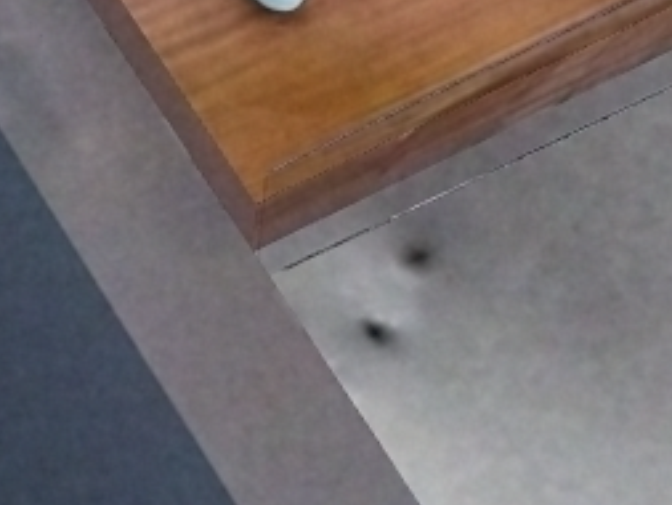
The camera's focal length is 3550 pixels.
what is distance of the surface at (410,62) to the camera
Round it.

Roughly 114 centimetres from the viewpoint.

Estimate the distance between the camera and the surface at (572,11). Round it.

Depth: 115 centimetres.

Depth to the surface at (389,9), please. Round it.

Looks like 115 centimetres.

